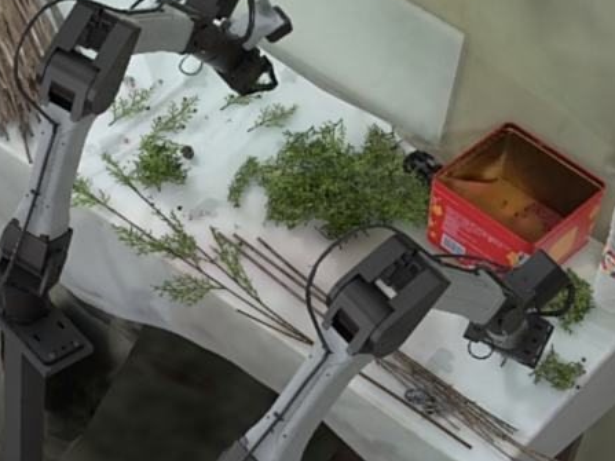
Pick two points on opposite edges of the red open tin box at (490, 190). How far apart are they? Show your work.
Actual size ≈ 25.3 cm
Endpoints: (433, 177), (596, 214)
Apparent size = √((596 - 433)² + (214 - 177)²) = 167 px
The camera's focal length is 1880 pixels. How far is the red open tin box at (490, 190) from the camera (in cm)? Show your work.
Distance = focal length · actual size / apparent size = 1880 · 25.3 / 167 = 284.8 cm
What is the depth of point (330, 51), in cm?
303.0
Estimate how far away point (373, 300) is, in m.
2.226
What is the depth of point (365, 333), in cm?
221.5
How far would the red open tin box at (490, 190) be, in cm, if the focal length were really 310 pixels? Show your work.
Distance = focal length · actual size / apparent size = 310 · 25.3 / 167 = 47.0 cm
